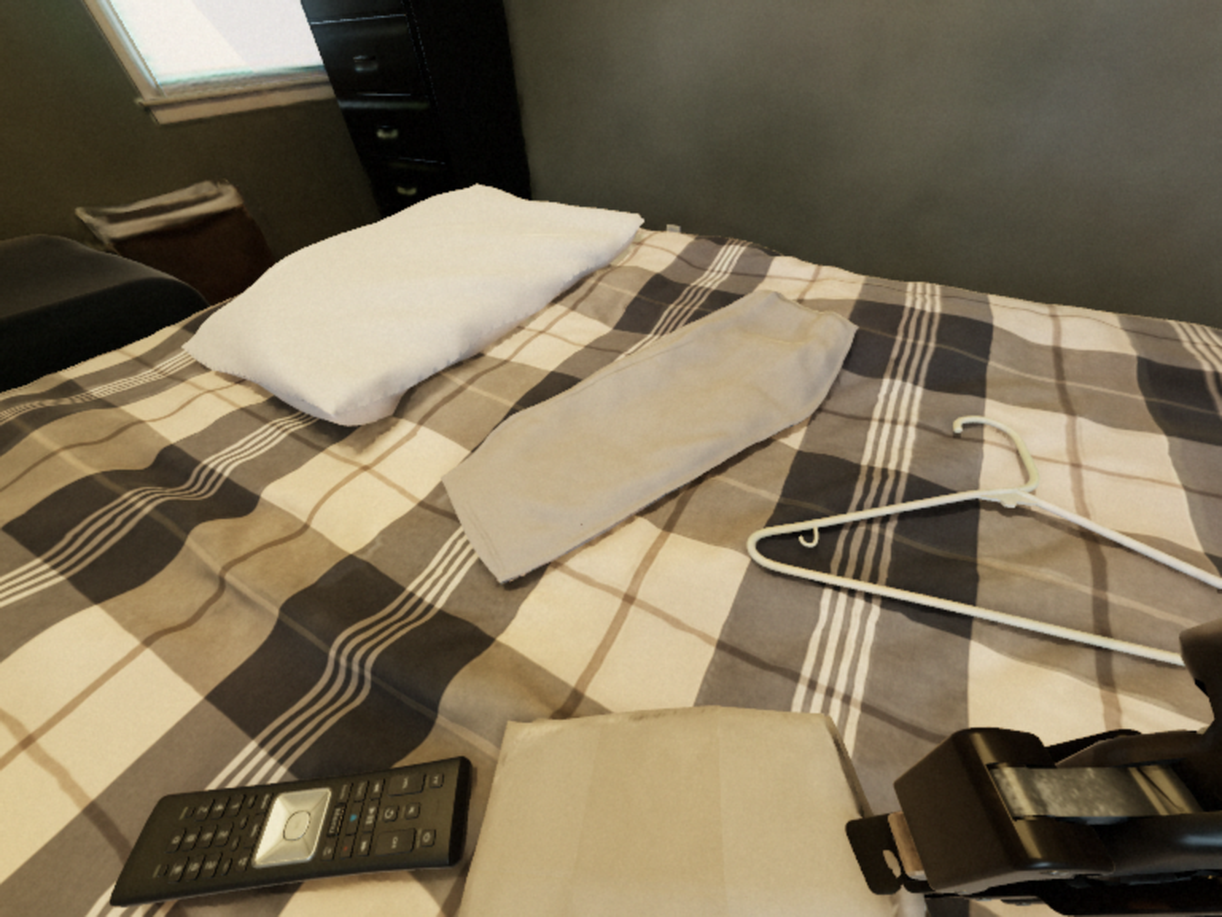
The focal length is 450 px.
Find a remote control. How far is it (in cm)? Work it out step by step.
Pixel: (159, 862)
Edge pixels: (130, 851), (469, 810)
Size in pixels = √((469 - 130)² + (851 - 810)²) = 341 px
Physical size ≈ 18.9 cm
Distance = focal length · physical size / size in pixels = 450 · 18.9 / 341 = 24.9 cm
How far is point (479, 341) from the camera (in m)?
0.62
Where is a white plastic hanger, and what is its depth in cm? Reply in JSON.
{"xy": [1007, 495], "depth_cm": 39.4}
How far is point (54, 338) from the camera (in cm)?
101.7
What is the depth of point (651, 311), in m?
0.70
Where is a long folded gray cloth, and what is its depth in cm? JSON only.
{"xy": [643, 449], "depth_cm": 46.3}
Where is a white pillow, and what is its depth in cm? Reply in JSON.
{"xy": [435, 266], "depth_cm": 64.6}
